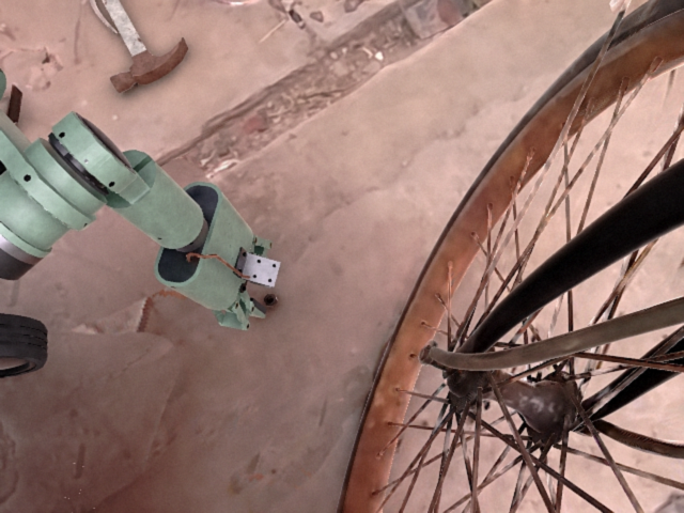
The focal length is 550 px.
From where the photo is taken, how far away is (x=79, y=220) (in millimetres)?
344

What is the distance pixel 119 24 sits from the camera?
2.709 feet

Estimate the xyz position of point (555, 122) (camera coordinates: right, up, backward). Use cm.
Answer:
(18.8, 11.8, -48.2)

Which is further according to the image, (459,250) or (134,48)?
(134,48)

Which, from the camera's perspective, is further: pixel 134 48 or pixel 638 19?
pixel 134 48

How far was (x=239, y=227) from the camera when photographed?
535mm

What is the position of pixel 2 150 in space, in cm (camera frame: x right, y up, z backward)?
(-20.5, 6.4, -33.0)

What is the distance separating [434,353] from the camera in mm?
347

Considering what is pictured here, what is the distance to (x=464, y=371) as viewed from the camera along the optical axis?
1.169 ft

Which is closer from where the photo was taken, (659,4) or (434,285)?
(659,4)

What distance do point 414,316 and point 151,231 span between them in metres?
0.32

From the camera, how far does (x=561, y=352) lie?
22.9cm

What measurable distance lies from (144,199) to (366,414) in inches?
14.05

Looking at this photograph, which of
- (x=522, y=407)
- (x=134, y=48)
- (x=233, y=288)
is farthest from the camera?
(x=134, y=48)

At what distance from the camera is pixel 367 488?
552 mm

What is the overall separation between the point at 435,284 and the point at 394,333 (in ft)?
0.25

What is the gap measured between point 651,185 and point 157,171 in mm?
308

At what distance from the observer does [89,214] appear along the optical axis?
1.156 ft

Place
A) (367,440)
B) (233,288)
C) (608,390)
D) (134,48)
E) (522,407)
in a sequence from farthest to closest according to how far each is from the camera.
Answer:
1. (134,48)
2. (367,440)
3. (233,288)
4. (522,407)
5. (608,390)

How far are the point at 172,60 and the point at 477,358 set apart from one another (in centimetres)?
70.0

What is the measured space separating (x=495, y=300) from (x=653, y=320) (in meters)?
0.20

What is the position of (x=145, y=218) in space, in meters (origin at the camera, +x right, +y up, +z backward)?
(-0.144, 0.028, -0.401)

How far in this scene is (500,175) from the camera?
0.55m
